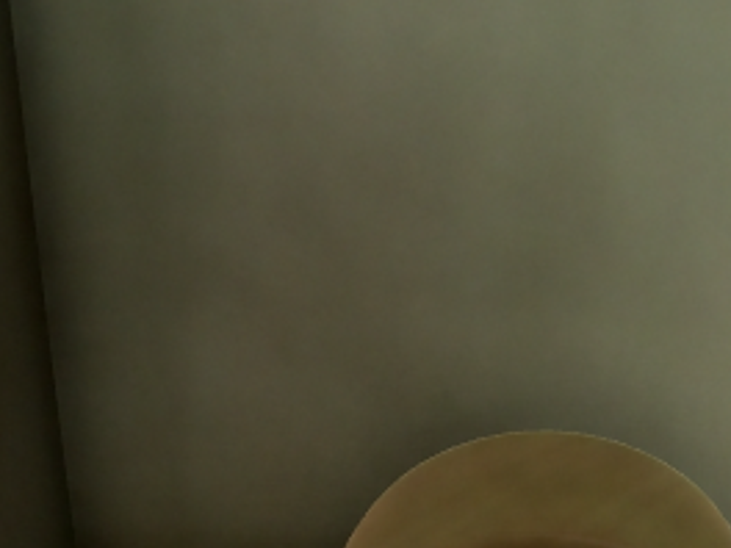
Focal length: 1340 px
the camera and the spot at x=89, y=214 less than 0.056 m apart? no
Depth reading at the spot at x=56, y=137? Roughly 0.107 m.
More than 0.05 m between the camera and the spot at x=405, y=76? yes
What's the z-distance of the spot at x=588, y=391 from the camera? Around 0.107 m.
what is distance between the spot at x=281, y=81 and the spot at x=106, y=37 They're about 0.013 m apart.
